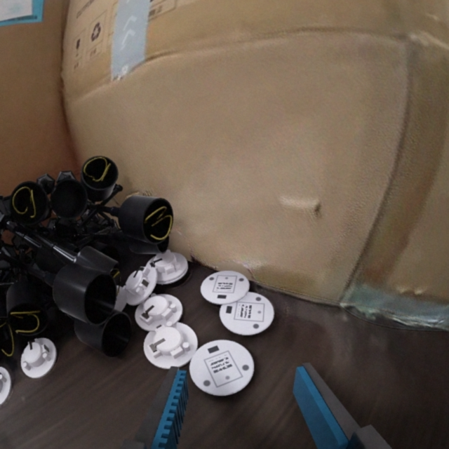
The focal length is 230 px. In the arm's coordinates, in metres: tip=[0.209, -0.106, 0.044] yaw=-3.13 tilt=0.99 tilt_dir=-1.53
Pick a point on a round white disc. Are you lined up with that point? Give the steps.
Round white disc: at (226, 359)
Going straight down, the gripper lands at: (240, 403)
Gap right in the image ≈ -0.008 m
Gap up in the image ≈ 0.027 m
Image right, in the arm's axes = (cos(yaw), sin(yaw)) = (cos(-3.13), sin(-3.13)) = (-1.000, -0.012)
Image up, in the arm's axes = (-sin(yaw), cos(yaw)) = (0.012, -1.000)
Move = gap right * image right + gap up * image up = -0.008 * (-1.000, -0.012) + 0.027 * (0.012, -1.000) = (0.008, -0.027) m
Goal = tip + move = (0.209, -0.106) + (0.008, -0.027) = (0.217, -0.133) m
Length of the move = sqrt(0.008^2 + (-0.027)^2) = 0.028 m
Lined up (within 0.02 m)? 0.028 >= 0.02, so no
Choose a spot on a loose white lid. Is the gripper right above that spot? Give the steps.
Loose white lid: at (150, 307)
Going straight down, the gripper lands at: (240, 403)
Gap right in the image ≈ -0.064 m
Gap up in the image ≈ 0.067 m
Image right, in the arm's axes = (cos(yaw), sin(yaw)) = (cos(-3.13), sin(-3.13)) = (-1.000, -0.012)
Image up, in the arm's axes = (-sin(yaw), cos(yaw)) = (0.012, -1.000)
Move = gap right * image right + gap up * image up = -0.064 * (-1.000, -0.012) + 0.067 * (0.012, -1.000) = (0.065, -0.066) m
Goal = tip + move = (0.209, -0.106) + (0.065, -0.066) = (0.274, -0.172) m
Length of the move = sqrt(0.065^2 + (-0.066)^2) = 0.093 m
Lined up (within 0.02 m)? 0.093 >= 0.02, so no
